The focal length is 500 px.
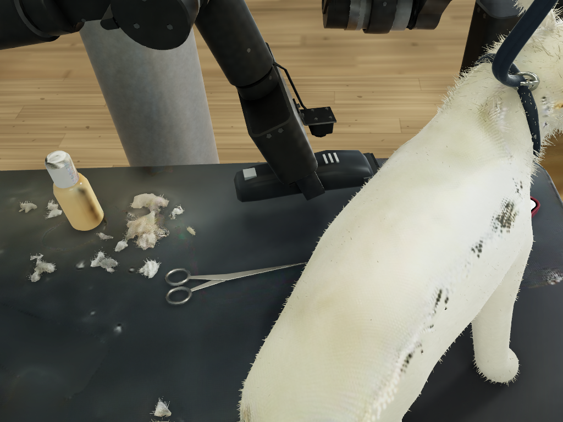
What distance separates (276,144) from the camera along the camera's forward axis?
1.516 feet

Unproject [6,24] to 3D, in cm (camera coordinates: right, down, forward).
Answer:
(-21.7, -14.7, 39.4)

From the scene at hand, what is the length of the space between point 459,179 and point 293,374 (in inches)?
6.77

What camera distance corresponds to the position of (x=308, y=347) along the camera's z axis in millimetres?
280

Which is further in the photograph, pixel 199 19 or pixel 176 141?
pixel 176 141

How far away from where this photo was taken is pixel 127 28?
354mm

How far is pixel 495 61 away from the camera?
31.2 centimetres

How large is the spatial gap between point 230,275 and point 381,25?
0.395 metres

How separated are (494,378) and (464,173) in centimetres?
23.0

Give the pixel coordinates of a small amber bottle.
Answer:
(77, 202)

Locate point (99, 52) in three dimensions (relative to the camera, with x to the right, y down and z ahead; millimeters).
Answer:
(-280, -244, 768)

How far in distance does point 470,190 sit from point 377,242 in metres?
0.075

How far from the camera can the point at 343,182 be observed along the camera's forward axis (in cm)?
58.7

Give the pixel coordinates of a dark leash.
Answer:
[518, 33]

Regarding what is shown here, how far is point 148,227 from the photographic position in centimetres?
61.8

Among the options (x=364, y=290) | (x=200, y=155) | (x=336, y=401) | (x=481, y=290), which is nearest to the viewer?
(x=336, y=401)

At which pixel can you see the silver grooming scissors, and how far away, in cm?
(222,278), 57.0 cm

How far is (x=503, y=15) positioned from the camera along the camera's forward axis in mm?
452

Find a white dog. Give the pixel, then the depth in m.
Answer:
(357,357), 0.271 m

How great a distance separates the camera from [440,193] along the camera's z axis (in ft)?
1.093

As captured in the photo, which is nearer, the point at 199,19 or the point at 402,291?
the point at 402,291
